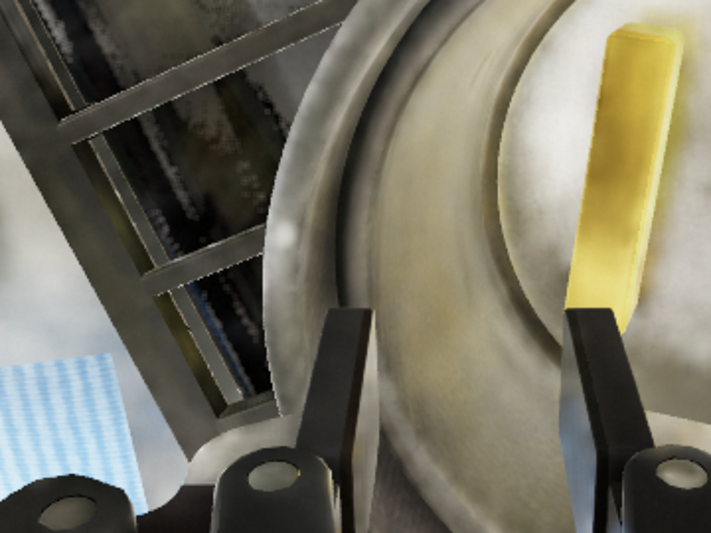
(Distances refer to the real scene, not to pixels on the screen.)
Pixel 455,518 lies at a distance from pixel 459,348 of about 4.4 centimetres.
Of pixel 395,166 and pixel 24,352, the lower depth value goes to pixel 395,166.
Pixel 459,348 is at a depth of 24.2 centimetres.
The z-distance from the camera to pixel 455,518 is 21.4 centimetres.
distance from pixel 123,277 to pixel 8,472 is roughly 8.4 centimetres
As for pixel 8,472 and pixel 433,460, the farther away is pixel 8,472.
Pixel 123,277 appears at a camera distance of 31.4 centimetres.
